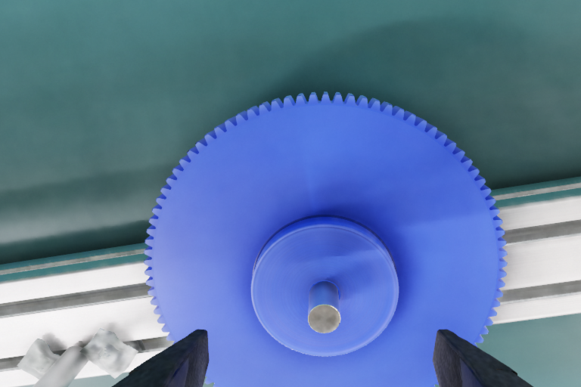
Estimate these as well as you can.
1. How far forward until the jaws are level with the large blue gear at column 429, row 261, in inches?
It's 1.8 inches.
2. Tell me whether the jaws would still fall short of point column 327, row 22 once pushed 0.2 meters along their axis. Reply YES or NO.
NO.
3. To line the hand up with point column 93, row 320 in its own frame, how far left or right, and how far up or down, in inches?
The gripper should go 4.4 inches left and 1.1 inches down.
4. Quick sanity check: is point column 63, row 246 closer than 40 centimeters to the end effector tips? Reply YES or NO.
YES.
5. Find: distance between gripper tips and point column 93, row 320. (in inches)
5.3 inches, roughly.
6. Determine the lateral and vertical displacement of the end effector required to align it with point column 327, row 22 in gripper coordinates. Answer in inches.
Move 0.1 inches right and 4.2 inches up.
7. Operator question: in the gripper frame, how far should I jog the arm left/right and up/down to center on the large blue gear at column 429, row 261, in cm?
Go 4.5 centimeters right and 1.3 centimeters up.
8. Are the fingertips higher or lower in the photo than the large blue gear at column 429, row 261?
The fingertips are lower in the photo.
